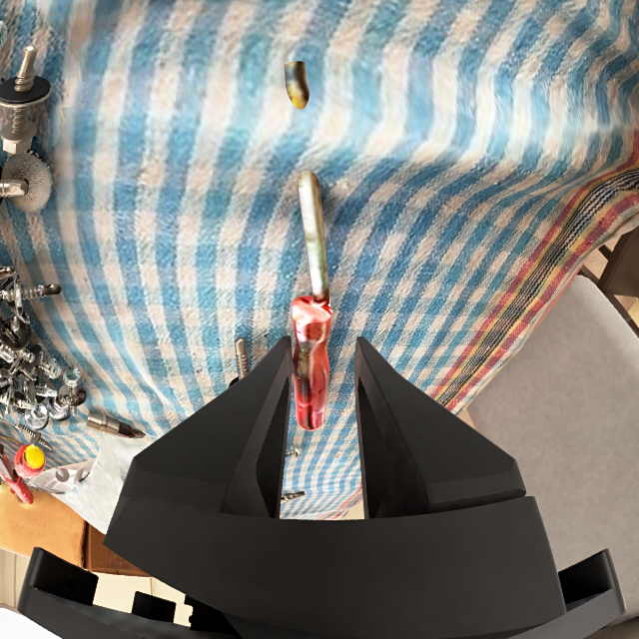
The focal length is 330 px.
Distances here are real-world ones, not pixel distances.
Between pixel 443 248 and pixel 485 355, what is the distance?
0.293 ft

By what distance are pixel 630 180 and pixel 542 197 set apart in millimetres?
47

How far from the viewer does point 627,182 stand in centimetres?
7.8

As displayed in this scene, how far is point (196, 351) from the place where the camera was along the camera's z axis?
12.0 cm

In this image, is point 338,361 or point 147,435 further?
point 147,435

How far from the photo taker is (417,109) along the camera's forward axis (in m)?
0.062

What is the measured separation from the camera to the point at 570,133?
0.214ft

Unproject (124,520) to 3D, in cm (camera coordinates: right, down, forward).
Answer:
(-3.0, 3.1, 3.6)

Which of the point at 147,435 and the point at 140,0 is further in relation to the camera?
the point at 147,435

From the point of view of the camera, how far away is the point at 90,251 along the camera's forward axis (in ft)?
0.261

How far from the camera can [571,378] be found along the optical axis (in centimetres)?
19.4

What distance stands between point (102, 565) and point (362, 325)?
15.58 inches

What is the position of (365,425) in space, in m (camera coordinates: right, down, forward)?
(0.015, 0.034, 0.101)

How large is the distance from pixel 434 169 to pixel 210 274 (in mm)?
71

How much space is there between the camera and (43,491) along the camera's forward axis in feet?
0.806

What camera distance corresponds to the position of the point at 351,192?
3.16 inches

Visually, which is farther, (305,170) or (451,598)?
(305,170)

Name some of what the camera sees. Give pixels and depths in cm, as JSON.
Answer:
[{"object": "red screwdriver", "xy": [308, 333], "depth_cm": 10.0}, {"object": "roofing screw", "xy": [74, 397], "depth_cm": 11.3}]
